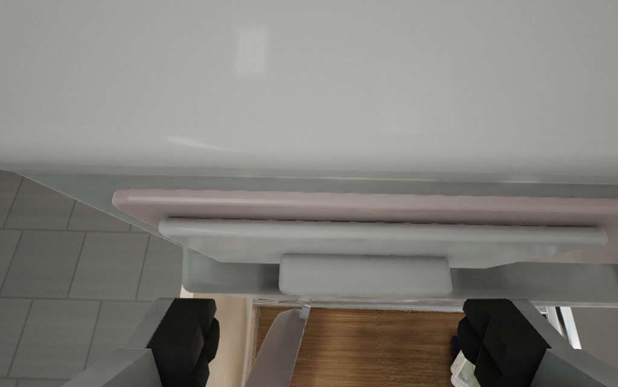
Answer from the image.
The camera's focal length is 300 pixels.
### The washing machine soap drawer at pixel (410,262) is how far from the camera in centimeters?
8.4 centimeters

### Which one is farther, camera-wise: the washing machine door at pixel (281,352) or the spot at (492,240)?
The washing machine door at pixel (281,352)

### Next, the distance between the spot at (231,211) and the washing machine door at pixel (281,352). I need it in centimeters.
16.9 centimeters

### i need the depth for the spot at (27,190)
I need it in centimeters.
148.0 centimeters

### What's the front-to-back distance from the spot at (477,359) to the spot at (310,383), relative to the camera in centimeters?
36.7 centimeters

